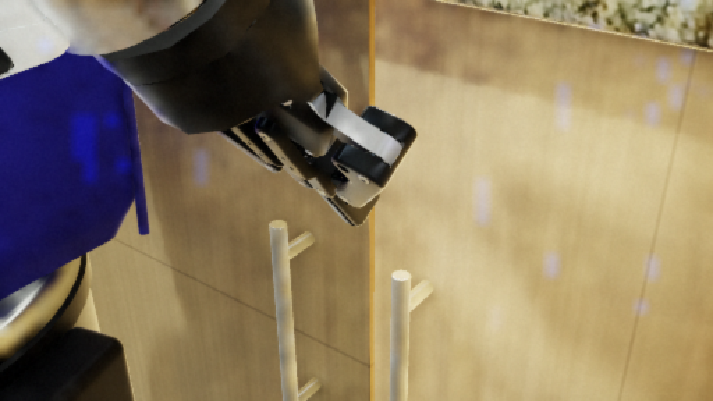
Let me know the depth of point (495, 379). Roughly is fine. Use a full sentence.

Point (495, 379) lies at roughly 50 cm from the camera.

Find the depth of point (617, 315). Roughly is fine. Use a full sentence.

Point (617, 315) appears at a camera distance of 43 cm.

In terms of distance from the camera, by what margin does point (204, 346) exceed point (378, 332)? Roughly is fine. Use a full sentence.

How much farther point (204, 346) is than point (378, 332) from the camera: 16 cm.

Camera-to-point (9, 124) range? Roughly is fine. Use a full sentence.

The camera sees point (9, 124) at a depth of 43 cm.

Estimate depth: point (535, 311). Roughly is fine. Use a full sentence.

The estimated depth of point (535, 311) from the camera is 46 cm.

